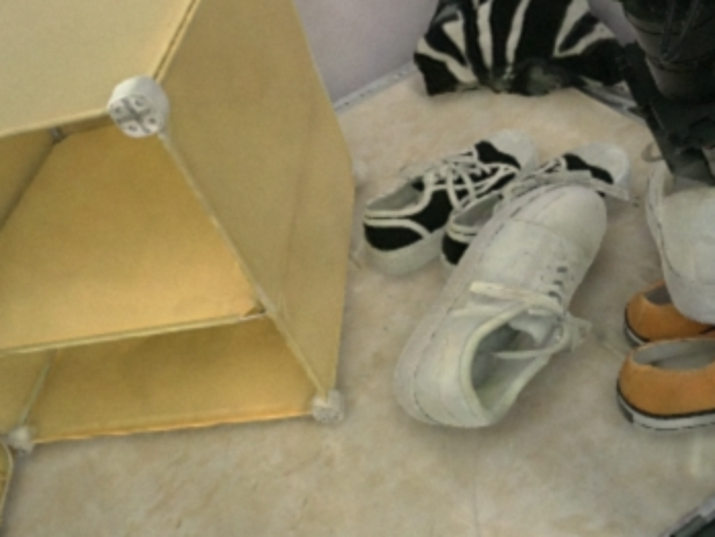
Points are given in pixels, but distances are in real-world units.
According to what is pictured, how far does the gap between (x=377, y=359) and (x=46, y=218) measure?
0.384 meters

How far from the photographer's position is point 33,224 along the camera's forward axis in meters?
0.691

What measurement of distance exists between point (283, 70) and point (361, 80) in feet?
1.355

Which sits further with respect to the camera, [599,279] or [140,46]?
[599,279]

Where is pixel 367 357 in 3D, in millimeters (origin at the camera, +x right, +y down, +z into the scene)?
(11, 90, 649)

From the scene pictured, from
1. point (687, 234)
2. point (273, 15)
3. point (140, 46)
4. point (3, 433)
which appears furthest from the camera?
point (3, 433)

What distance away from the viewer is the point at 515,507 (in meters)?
0.508

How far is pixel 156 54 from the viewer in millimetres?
401

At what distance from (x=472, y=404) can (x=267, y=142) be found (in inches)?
10.72

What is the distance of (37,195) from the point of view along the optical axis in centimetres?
73.1

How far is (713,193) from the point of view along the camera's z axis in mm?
429

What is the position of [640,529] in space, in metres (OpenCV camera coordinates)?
(0.211, 0.195, 0.470)

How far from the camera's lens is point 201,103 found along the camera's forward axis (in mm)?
433

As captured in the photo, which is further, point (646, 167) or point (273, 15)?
point (646, 167)

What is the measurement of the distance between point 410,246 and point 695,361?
29.5cm

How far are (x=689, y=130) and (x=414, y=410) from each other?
0.300 m

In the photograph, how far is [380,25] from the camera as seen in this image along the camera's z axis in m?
0.962

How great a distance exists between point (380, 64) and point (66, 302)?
2.037 ft

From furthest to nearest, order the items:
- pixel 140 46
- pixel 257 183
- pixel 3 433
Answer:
pixel 3 433, pixel 257 183, pixel 140 46

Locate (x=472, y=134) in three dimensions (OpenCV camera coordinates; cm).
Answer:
(15.4, -17.9, 84.7)

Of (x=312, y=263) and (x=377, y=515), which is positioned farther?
(x=312, y=263)

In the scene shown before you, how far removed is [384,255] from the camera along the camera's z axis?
0.692 meters

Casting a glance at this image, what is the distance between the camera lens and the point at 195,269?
564mm
